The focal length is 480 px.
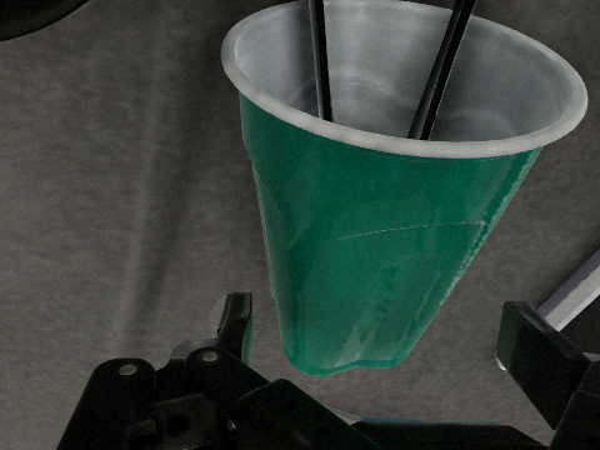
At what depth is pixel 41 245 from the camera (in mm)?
221

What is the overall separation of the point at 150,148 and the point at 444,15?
0.121 m

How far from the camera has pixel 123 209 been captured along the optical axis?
20.9 centimetres

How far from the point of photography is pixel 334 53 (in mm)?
175

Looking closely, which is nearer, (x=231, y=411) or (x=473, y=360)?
(x=231, y=411)

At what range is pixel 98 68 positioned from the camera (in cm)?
17.8

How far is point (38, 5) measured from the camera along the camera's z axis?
91 millimetres

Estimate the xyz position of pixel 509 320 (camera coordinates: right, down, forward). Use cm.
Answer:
(6.8, 3.1, 15.9)

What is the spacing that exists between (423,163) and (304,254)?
4.6cm

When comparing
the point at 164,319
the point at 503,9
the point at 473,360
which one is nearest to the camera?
the point at 503,9

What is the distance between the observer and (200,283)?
237 millimetres

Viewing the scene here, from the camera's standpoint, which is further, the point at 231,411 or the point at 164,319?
the point at 164,319

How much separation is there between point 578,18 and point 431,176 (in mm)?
118

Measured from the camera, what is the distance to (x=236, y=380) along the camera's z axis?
10.6cm

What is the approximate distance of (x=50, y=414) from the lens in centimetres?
28.9

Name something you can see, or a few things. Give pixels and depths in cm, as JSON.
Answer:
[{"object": "black plastic utensil", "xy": [419, 131], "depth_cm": 18.0}]

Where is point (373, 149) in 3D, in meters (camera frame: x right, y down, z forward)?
(0.015, -0.016, 0.099)

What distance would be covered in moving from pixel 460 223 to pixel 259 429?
7.1 cm
